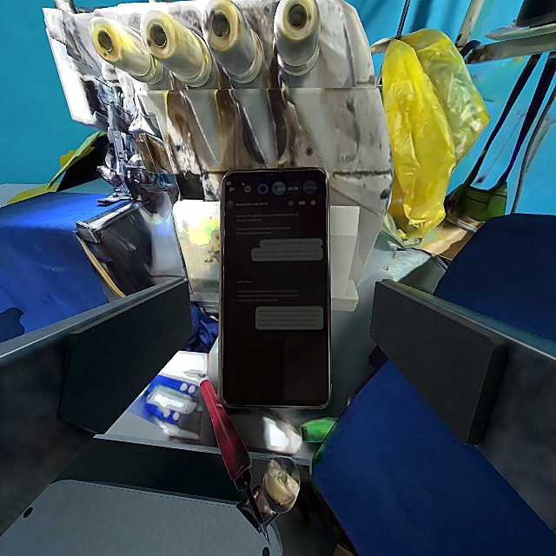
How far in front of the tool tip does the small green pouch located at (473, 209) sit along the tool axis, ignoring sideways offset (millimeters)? About 268 mm
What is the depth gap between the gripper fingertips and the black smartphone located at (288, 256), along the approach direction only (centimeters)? About 4.2 cm
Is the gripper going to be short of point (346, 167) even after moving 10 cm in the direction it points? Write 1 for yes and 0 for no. 0
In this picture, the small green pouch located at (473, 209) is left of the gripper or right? Right
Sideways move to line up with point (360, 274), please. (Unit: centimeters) 8.0 cm right
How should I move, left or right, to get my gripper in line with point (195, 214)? Left
